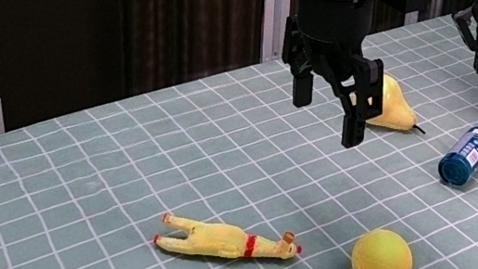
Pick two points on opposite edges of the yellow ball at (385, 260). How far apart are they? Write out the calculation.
Physical span ≈ 6.2 cm
Opposite edges: (352, 260), (412, 260)
Span in the image = 412 − 352 = 60 px
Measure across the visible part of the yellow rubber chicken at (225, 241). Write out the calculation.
Physical span ≈ 3.4 cm
Opposite edges: (223, 256), (228, 224)
Span in the image = √((228 − 223)² + (256 − 224)²) = 32 px
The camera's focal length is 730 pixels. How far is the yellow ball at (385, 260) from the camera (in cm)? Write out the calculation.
Depth = focal length × physical span / span in the image = 730 × 6.2 / 60 = 75.4 cm
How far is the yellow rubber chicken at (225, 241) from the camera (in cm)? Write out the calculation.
Depth = focal length × physical span / span in the image = 730 × 3.4 / 32 = 77.6 cm
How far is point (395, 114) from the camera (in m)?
1.041
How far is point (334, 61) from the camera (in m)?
0.725
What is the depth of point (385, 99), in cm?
103.4
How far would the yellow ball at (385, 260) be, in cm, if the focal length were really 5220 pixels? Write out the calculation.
Depth = focal length × physical span / span in the image = 5220 × 6.2 / 60 = 539.4 cm
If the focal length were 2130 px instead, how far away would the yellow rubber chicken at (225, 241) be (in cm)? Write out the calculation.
Depth = focal length × physical span / span in the image = 2130 × 3.4 / 32 = 226.3 cm
